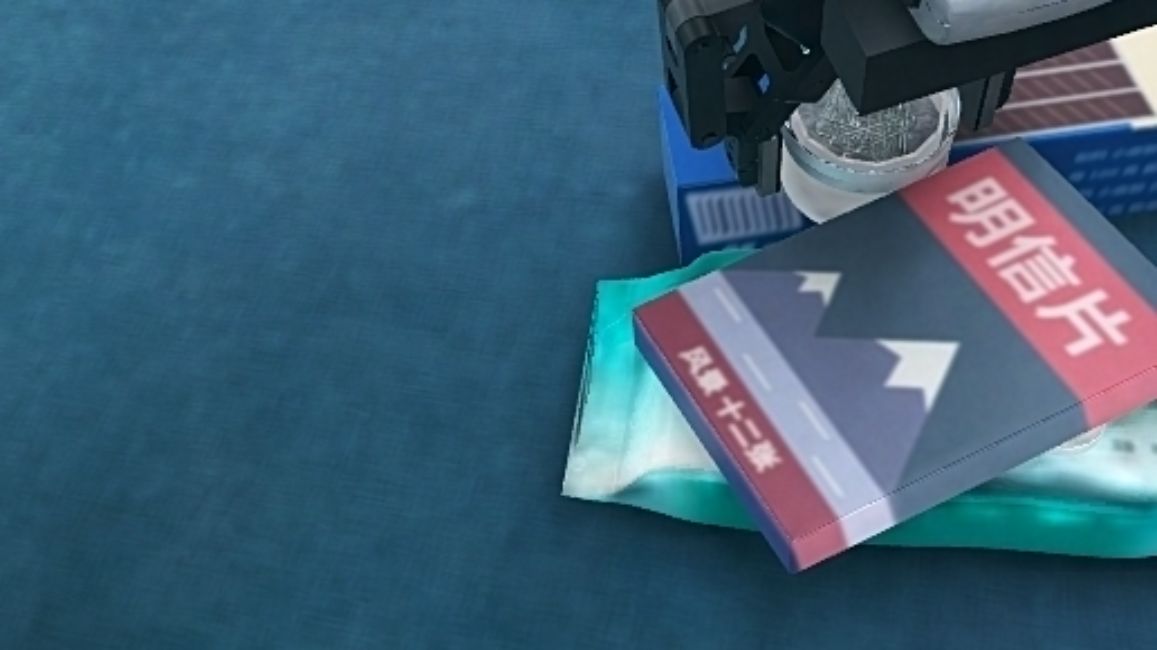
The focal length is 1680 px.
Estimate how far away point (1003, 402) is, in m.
0.490
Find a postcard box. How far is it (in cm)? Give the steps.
Position in the image: (877, 305)
Edges: (703, 445), (1127, 240)
Size in pixels = √((1127 - 703)² + (445 - 240)²) = 471 px
True size ≈ 15.0 cm
Depth = focal length · true size / size in pixels = 1680 · 15.0 / 471 = 53.5 cm
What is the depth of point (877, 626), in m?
0.518
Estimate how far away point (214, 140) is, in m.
0.719
